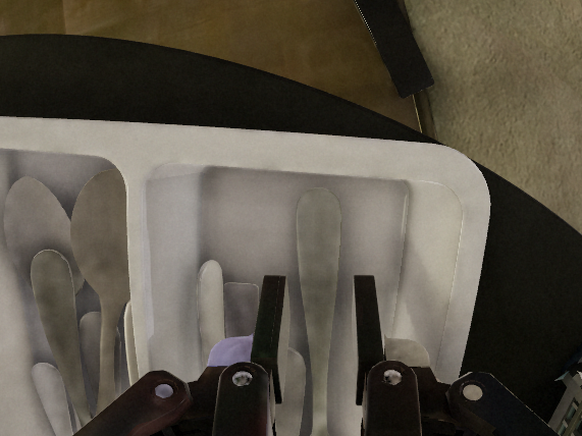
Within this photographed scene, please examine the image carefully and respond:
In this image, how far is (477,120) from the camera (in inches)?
32.54

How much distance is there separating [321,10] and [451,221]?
0.81 metres

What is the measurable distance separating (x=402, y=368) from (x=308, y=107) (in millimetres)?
95

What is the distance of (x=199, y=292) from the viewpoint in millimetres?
144

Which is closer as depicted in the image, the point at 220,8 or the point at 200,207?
the point at 200,207

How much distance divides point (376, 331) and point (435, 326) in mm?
24

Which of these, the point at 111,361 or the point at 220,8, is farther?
the point at 220,8

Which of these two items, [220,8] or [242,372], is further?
[220,8]

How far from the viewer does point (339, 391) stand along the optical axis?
0.17m

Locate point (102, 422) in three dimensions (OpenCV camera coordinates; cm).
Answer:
(-4.3, 4.7, 8.4)

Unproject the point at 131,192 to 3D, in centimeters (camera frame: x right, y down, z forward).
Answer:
(-4.4, -0.6, 11.2)

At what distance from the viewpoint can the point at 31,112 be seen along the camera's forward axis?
15.7 cm

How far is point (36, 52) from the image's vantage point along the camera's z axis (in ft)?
0.49

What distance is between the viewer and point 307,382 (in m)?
0.17

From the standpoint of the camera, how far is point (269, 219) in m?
0.16

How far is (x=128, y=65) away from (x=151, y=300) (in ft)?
0.29

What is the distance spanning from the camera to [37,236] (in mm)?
161

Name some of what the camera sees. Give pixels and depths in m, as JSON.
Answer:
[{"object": "spoon", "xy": [61, 328], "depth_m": 0.163}, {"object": "utensil", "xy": [207, 307], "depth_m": 0.148}, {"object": "forks", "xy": [319, 207], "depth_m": 0.150}]
